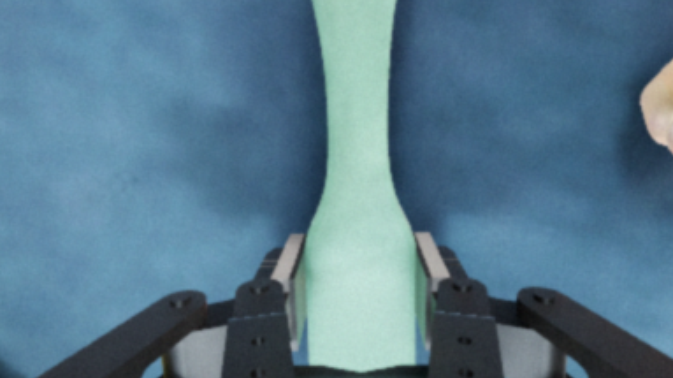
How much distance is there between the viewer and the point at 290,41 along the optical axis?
0.483ft

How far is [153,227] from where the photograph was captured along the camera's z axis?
0.17 meters

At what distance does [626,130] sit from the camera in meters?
0.15

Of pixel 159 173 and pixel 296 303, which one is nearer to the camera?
pixel 296 303

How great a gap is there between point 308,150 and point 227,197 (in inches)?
1.40

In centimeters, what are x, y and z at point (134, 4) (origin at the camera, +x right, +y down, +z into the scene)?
(-6.9, -6.4, 14.6)

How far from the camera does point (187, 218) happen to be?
166 mm

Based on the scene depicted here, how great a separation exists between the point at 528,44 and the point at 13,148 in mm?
189

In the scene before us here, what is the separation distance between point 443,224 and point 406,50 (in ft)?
0.21

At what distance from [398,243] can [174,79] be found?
0.10m

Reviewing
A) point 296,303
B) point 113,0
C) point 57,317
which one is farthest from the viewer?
point 57,317

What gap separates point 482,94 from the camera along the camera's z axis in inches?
5.87

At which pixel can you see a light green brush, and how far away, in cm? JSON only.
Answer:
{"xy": [352, 259], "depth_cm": 13.7}

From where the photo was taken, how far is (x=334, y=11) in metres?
0.12

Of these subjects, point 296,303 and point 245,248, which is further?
point 245,248

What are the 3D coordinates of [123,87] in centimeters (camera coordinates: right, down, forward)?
(-7.6, -3.7, 15.4)

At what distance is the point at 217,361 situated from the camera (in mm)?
108

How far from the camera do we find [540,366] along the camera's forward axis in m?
0.10
